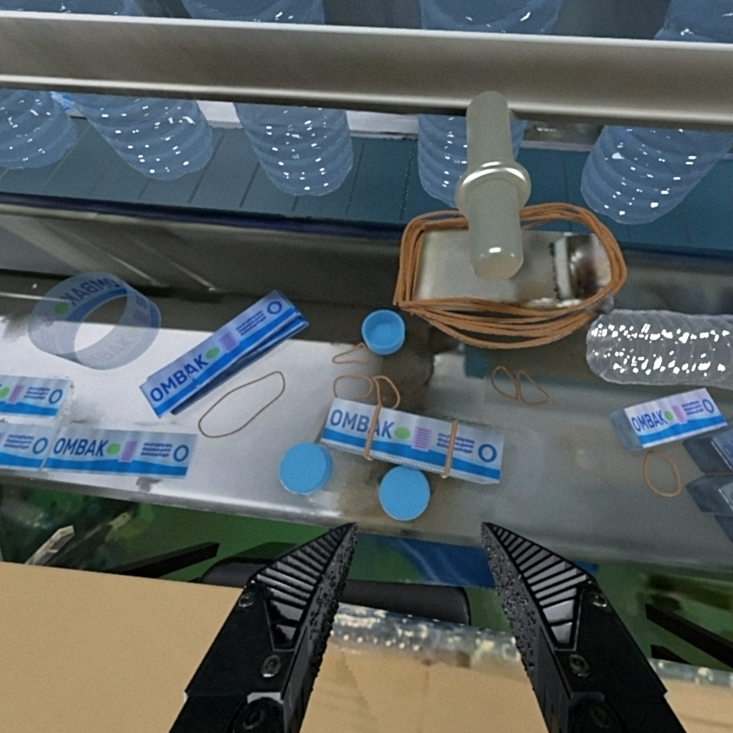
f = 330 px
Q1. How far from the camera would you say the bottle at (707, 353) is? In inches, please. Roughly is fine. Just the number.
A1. 8

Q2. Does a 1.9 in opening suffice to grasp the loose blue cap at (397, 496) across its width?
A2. Yep

